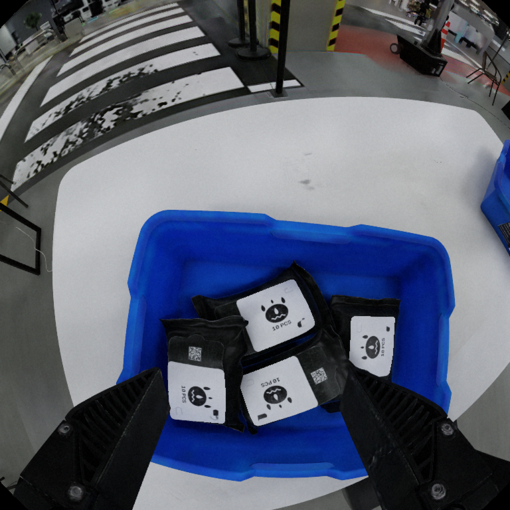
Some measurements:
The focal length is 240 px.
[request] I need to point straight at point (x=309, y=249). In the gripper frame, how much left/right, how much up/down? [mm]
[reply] right: 54 and up: 41
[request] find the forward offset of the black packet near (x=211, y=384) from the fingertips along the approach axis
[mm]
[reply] 71
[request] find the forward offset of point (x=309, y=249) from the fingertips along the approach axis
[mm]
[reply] 137
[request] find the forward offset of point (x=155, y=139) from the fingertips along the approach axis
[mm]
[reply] 272
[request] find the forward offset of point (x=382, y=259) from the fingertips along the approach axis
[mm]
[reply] 135
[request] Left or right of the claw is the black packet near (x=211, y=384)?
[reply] left
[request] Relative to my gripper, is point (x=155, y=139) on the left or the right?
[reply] left
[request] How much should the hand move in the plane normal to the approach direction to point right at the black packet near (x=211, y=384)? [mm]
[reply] left: 38 and down: 68
